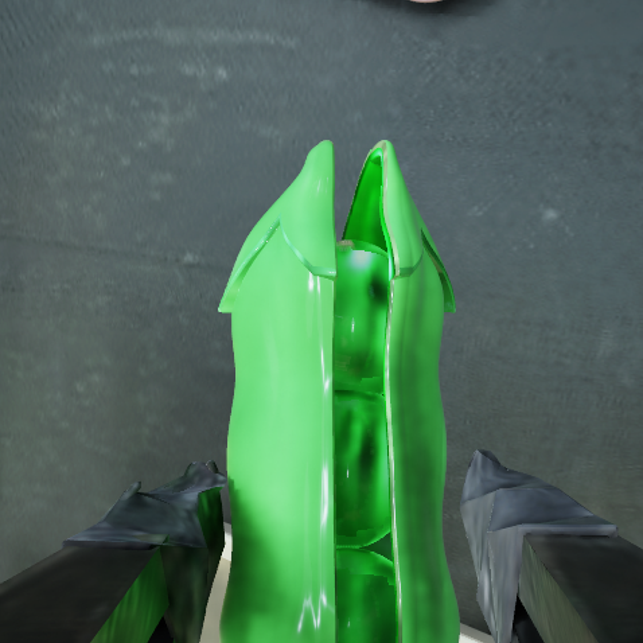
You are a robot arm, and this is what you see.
Q1. Pixel (347, 439) or pixel (6, 49): which one is farther away from the camera?
A1. pixel (6, 49)

Q2. Along the viewing direction, how far away is pixel (503, 534), in inches? Round it. Leave out the unit.
A2. 4

Q3. In this picture, how far from the camera is pixel (162, 432), in inches? Round it. Leave out the unit.
A3. 12

Q4. Pixel (406, 370) and pixel (217, 237): how much farther off is the second one, in inches? Round it. Leave out the unit.
A4. 7

Q5. How far apart are pixel (347, 439) and pixel (503, 534) in real space, point to point, in inches? Round it. Leave out the unit.
A5. 1

Q6. Tell me the distance from the camera to pixel (604, 11). I need it in inches. Round it. Leave out the unit.
A6. 10

